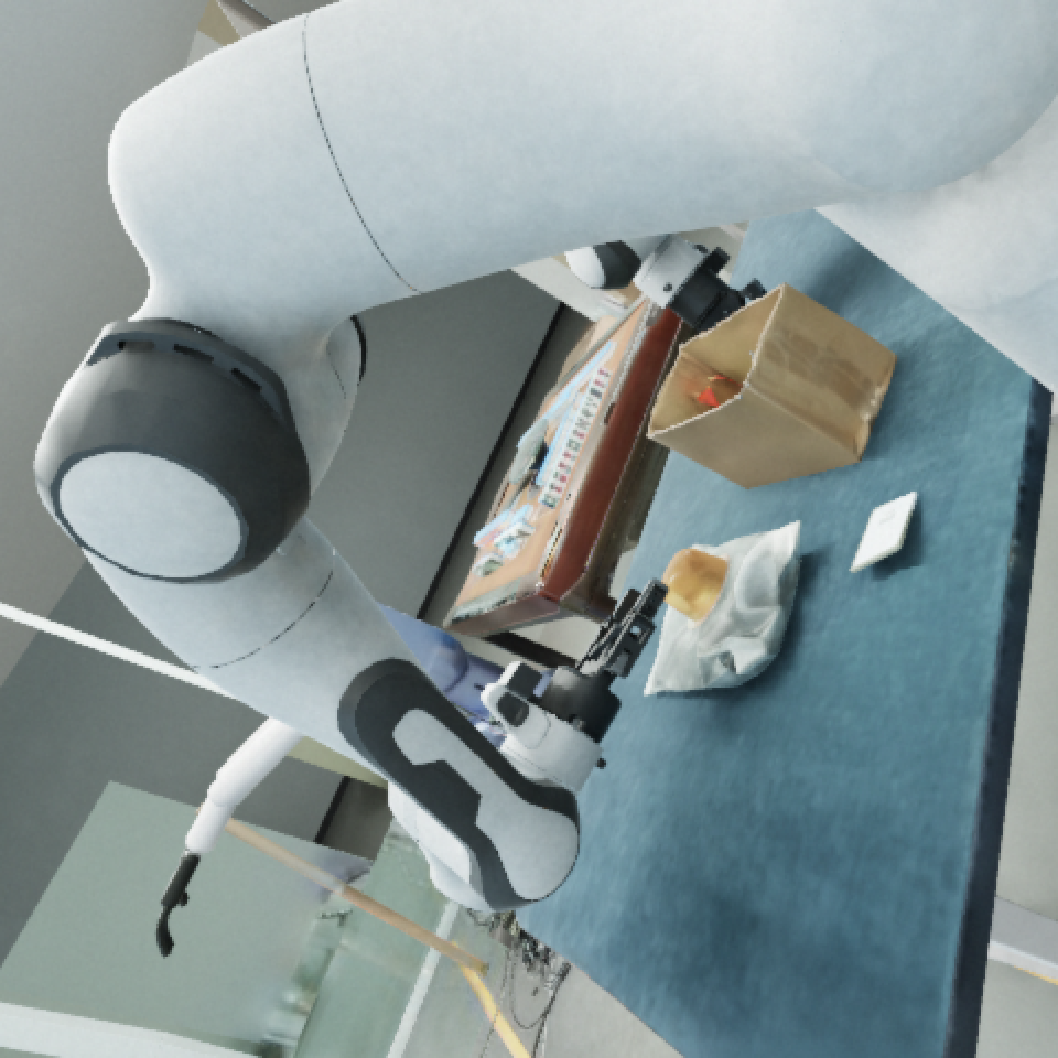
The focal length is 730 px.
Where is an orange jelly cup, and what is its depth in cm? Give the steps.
Pixel: (697, 571)
Endpoints: (665, 570), (718, 596)
Size in the image = √((718 - 665)² + (596 - 570)²) = 59 px
True size ≈ 6.6 cm
Distance = focal length × true size / size in the image = 730 × 6.6 / 59 = 81.7 cm
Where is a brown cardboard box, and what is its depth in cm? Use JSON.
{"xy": [783, 362], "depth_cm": 72.1}
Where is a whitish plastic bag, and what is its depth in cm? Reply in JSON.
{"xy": [768, 594], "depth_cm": 72.1}
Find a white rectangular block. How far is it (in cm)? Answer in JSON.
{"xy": [878, 530], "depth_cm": 66.2}
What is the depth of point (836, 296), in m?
0.99
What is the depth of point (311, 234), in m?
0.28
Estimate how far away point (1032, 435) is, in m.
0.58
